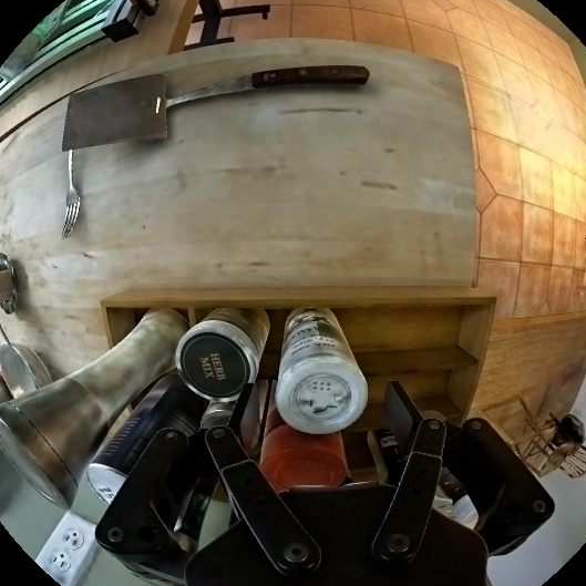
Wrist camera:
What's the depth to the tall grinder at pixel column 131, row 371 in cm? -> Maybe 15.2 cm.
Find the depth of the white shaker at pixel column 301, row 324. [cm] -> It's about 18.2 cm away.
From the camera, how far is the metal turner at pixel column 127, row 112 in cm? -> The depth is 17.7 cm.
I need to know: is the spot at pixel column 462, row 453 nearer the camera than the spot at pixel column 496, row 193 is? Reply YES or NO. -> YES
